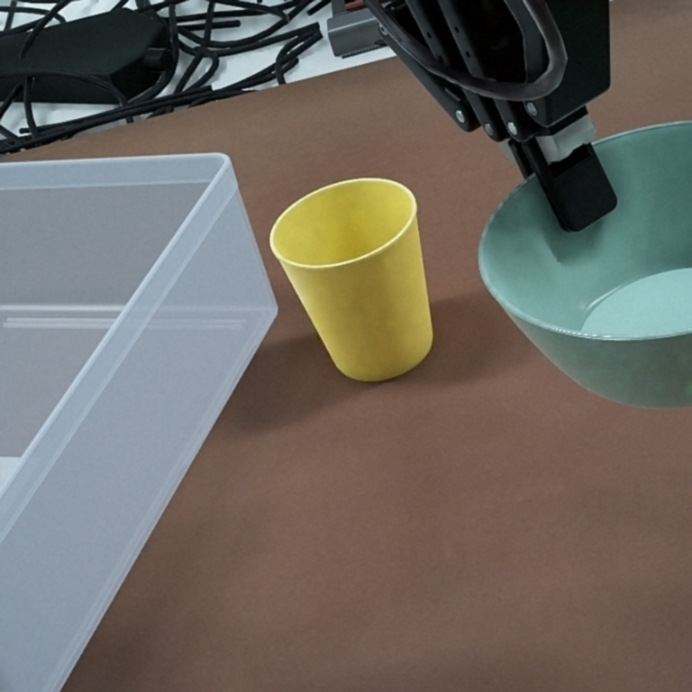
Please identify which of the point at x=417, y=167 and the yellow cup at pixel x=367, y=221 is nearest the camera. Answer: the yellow cup at pixel x=367, y=221
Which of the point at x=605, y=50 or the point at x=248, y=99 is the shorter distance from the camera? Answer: the point at x=605, y=50
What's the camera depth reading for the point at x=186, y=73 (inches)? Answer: around 45 inches
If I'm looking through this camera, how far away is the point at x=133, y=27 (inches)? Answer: around 47 inches
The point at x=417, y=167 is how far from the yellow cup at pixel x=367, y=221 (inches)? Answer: around 6 inches
